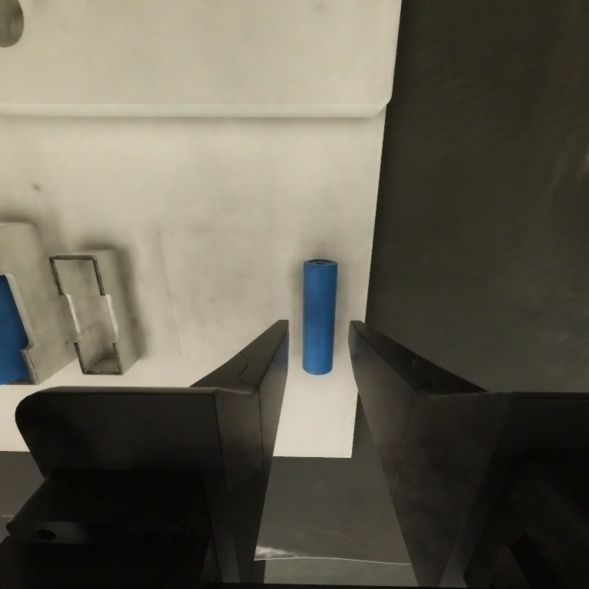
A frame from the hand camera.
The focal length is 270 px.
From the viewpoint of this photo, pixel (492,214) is twelve centimetres away.
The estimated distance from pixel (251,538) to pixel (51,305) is thirteen centimetres.
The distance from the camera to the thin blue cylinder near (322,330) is eleven centimetres.
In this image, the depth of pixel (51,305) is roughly twelve centimetres.
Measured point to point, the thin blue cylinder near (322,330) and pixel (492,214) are nine centimetres apart.
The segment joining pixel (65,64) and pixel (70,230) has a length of six centimetres.
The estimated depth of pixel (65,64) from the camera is eight centimetres.
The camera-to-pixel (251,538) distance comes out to six centimetres.
